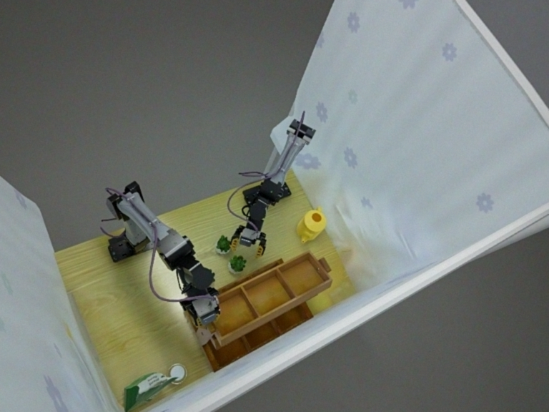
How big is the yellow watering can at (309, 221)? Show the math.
Real size ~ 11.0 cm
Opposite edges: (305, 213), (317, 236)
Size in the image = sqrt((317 - 305)**2 + (236 - 213)**2) = 26 px
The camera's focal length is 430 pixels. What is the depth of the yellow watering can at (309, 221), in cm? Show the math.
Depth = focal length * real size / size in the image = 430 * 11.0 / 26 = 181.9 cm
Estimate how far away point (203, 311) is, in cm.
113.6
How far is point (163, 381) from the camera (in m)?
1.32
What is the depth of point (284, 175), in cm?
151.3
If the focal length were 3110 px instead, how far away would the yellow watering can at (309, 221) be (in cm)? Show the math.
Depth = focal length * real size / size in the image = 3110 * 11.0 / 26 = 1315.8 cm
